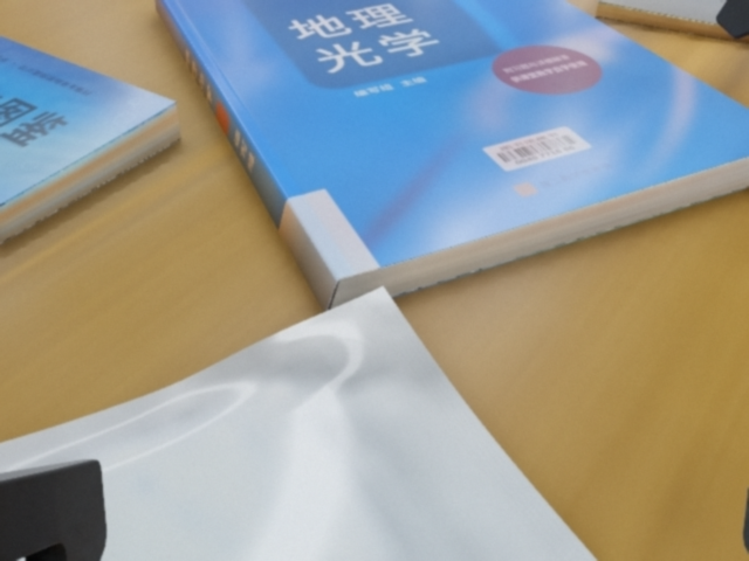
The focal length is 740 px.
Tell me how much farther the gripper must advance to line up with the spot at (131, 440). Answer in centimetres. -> 8.5 cm
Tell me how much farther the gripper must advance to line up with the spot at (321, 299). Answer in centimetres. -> 13.5 cm
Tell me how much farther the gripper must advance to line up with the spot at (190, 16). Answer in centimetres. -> 31.4 cm
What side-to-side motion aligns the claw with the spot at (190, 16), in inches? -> left 4.2 in
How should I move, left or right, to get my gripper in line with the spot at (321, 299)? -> left
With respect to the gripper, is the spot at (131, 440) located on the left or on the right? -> left
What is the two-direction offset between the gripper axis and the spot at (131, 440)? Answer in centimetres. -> left 7.5 cm, down 3.0 cm
